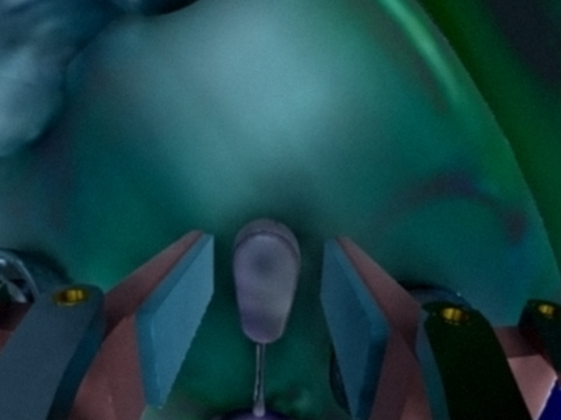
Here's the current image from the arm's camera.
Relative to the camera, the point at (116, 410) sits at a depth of 4 cm.
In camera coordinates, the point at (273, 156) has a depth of 12 cm.
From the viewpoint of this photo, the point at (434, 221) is 13 cm away.
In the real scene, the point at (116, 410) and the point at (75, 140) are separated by 11 cm, point to point.
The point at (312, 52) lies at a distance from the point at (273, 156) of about 4 cm.
